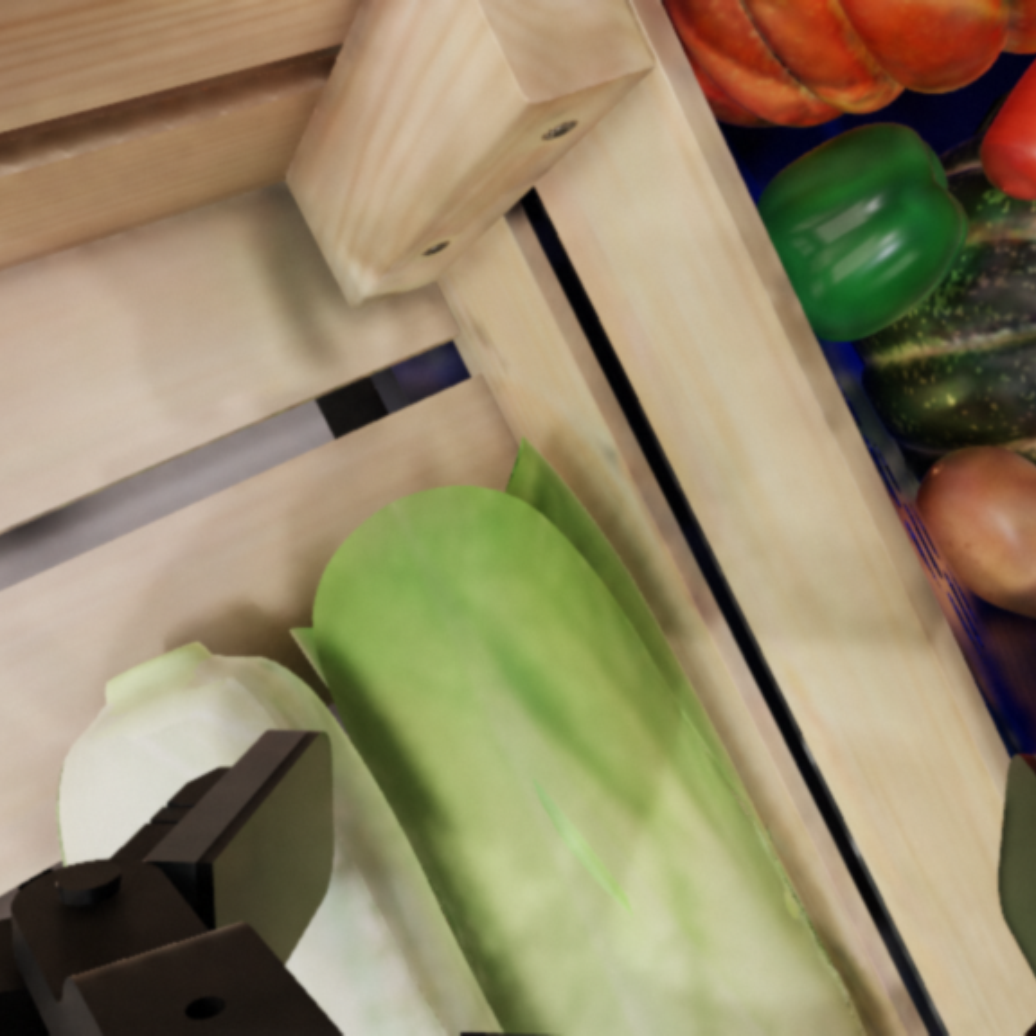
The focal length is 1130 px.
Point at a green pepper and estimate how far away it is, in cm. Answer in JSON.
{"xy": [875, 220], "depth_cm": 40.7}
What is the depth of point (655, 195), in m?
0.22
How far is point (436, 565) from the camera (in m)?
0.25
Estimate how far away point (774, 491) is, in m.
0.23
